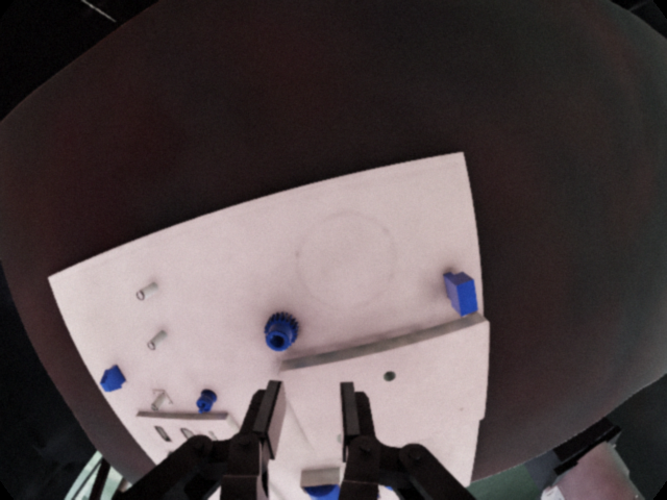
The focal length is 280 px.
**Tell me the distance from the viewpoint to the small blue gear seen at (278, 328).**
0.163 m

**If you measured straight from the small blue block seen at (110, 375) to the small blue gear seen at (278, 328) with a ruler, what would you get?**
0.185 m

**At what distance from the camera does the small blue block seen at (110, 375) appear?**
0.181 m

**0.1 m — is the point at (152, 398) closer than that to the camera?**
nope

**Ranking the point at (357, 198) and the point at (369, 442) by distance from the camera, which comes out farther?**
the point at (357, 198)

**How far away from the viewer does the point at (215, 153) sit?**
0.163 m

